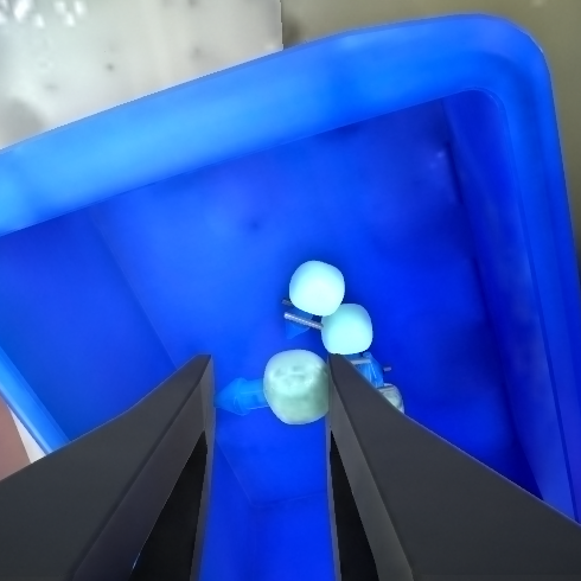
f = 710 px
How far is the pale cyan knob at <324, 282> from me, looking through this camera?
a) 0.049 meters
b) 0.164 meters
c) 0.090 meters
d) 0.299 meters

b

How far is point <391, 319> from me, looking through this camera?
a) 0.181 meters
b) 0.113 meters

a

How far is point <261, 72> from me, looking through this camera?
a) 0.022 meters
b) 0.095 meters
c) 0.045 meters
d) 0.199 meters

b

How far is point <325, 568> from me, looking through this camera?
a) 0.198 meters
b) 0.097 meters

a

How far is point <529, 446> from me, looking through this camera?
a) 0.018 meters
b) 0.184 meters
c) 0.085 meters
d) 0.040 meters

b

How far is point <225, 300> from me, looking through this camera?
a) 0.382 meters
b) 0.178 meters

b

